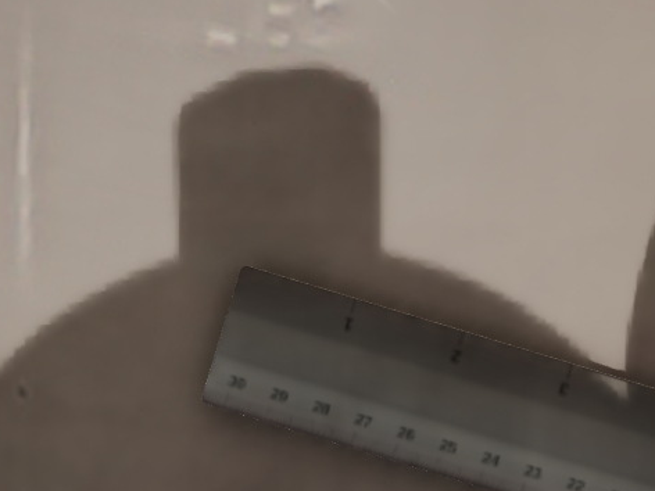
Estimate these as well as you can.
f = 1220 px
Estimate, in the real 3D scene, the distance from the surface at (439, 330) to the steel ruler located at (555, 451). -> I'd say 0.038 meters.
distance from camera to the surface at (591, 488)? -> It's about 0.273 meters away.
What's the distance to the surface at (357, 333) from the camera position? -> The camera is 0.276 meters from the surface at (357, 333).
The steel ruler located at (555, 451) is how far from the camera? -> About 0.273 meters.
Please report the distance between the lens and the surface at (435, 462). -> Its depth is about 0.276 meters.
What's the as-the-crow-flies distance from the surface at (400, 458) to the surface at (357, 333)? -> It's about 0.030 meters.
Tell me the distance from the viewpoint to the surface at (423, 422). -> Roughly 0.276 meters from the viewpoint.
